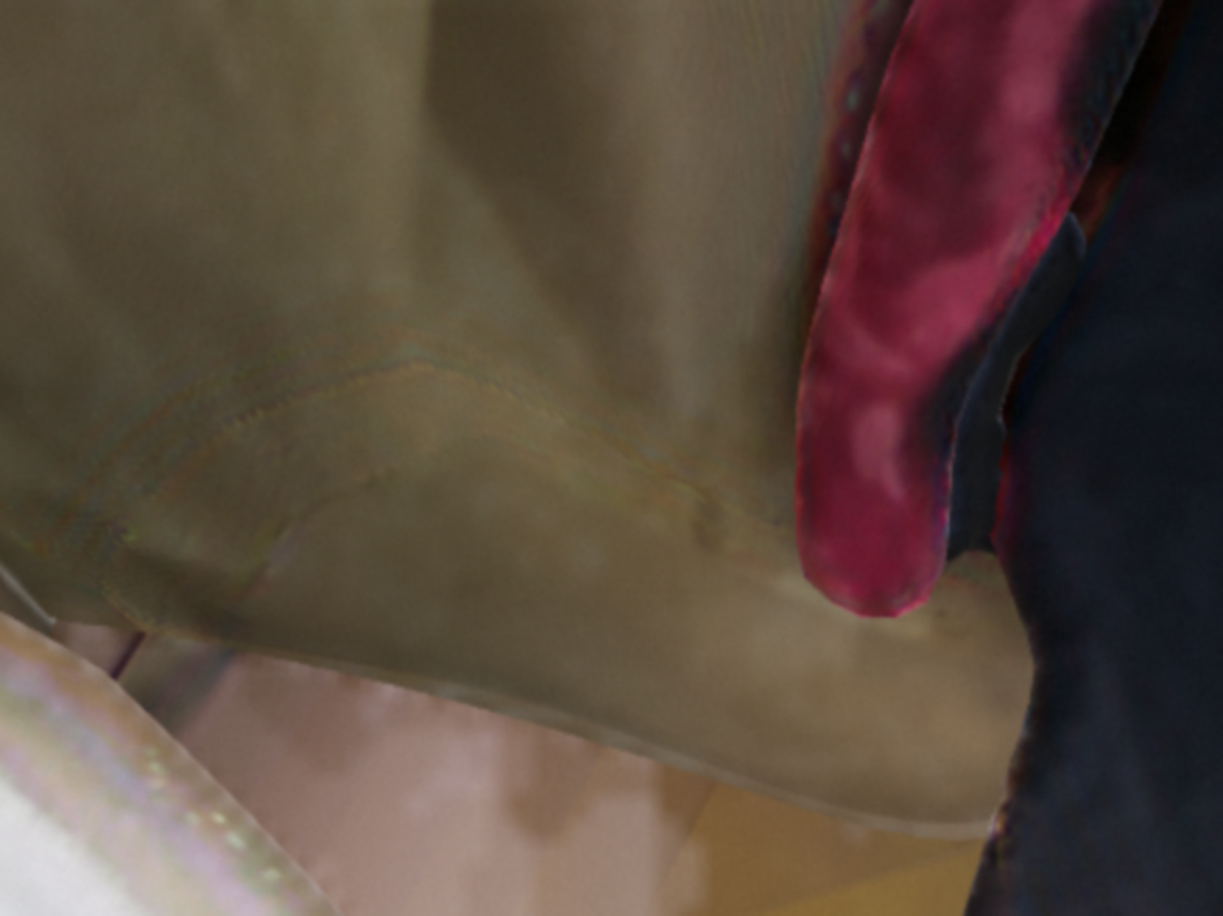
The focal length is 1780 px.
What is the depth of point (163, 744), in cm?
16.7
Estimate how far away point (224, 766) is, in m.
0.405
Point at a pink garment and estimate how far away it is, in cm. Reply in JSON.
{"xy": [936, 291], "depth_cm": 21.0}
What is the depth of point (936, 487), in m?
0.217
